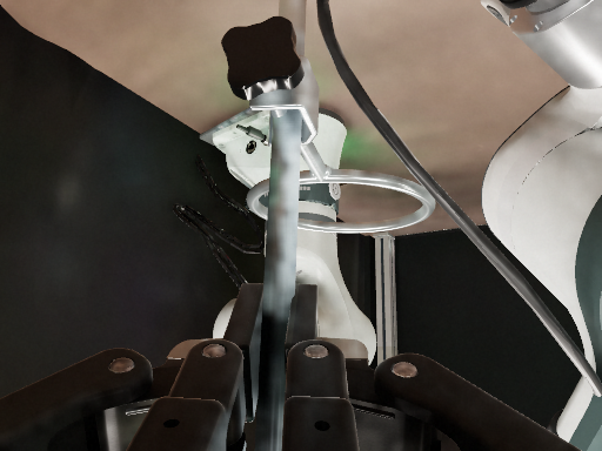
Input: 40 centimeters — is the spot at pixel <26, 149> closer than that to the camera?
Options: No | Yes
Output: No
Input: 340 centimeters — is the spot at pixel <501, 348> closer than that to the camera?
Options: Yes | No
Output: Yes
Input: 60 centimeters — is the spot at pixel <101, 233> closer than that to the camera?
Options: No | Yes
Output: No
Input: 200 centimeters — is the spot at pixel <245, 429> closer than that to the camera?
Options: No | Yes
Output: Yes
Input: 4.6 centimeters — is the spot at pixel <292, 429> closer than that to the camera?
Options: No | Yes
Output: No
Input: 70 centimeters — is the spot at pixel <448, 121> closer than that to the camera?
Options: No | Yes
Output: No
